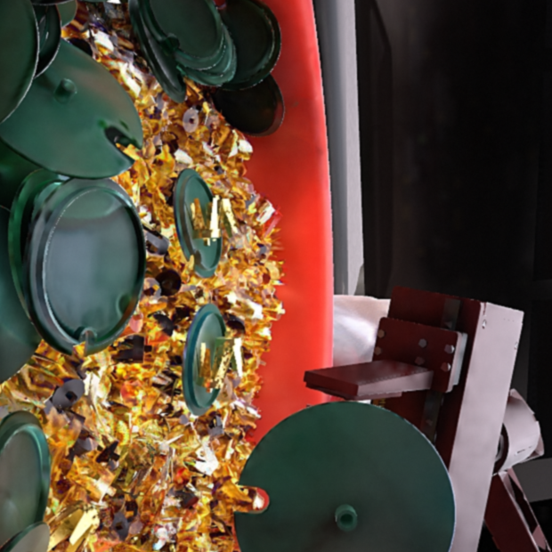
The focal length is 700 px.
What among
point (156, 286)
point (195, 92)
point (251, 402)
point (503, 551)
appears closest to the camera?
point (156, 286)

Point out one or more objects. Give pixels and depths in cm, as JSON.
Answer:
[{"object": "green disc", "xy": [384, 520], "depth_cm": 24.1}]

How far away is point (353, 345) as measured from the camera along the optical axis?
29.22 inches

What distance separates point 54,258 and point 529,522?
1.360 feet

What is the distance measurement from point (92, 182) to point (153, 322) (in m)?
0.164

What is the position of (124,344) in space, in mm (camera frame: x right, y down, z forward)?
(-91, 41, 425)

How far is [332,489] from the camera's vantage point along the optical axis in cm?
24.2

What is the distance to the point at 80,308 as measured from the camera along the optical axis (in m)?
0.295

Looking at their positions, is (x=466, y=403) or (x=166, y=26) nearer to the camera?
(x=466, y=403)

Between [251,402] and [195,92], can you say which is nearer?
[195,92]

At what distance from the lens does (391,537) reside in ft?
0.790

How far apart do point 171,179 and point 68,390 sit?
0.232 meters

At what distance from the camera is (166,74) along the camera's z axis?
50.1cm

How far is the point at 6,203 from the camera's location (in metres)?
0.295

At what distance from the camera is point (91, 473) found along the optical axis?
38.7cm

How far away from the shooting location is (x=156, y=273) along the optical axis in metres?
0.451

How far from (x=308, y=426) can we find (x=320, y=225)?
0.462 m

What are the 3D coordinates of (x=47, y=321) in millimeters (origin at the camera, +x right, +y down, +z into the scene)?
(-89, 18, 277)
